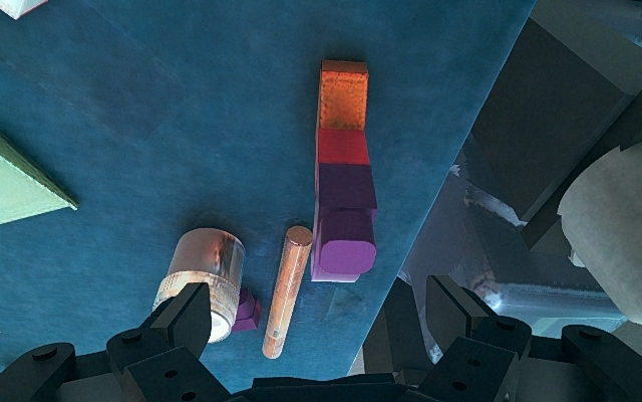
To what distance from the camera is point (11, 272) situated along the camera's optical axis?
1.393 feet

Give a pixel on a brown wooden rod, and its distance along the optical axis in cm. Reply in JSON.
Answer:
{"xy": [290, 283], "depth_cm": 39.9}

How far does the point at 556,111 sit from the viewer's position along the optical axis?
0.351 metres

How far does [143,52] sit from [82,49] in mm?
41

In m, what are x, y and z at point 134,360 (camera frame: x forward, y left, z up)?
(0.089, 0.044, -0.037)

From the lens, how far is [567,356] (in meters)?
0.095

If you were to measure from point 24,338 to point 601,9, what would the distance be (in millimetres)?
1021

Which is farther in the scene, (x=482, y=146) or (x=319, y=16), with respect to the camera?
(x=482, y=146)

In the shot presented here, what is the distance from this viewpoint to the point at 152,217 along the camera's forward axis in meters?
0.367

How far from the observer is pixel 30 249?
15.67 inches

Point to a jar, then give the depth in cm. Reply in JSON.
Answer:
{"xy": [219, 248], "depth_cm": 35.9}

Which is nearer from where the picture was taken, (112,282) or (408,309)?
(112,282)

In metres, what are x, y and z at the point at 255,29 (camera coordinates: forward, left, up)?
(0.249, 0.043, 0.112)

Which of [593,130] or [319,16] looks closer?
[319,16]

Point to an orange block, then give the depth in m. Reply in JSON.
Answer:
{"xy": [336, 93], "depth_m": 0.253}

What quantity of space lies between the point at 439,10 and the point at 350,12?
57mm

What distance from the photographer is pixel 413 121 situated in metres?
0.297

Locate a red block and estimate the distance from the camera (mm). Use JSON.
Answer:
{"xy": [332, 141], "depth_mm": 246}

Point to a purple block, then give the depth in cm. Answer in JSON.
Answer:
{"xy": [341, 234], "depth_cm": 19.0}

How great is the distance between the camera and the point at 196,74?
0.885ft

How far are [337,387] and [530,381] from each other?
5.2cm

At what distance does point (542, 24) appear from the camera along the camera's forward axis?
399 mm
